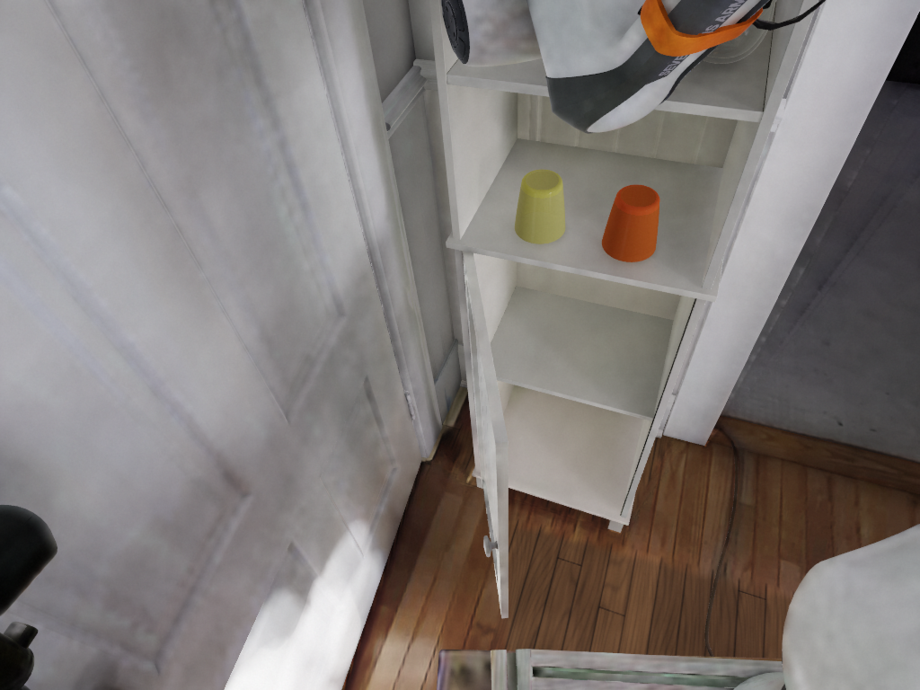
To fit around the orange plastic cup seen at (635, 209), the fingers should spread 0.069 m.
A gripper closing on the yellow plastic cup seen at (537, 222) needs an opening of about 0.066 m.
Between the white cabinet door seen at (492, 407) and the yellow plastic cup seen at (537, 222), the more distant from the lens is the yellow plastic cup.
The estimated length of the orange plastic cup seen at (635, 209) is 0.104 m.
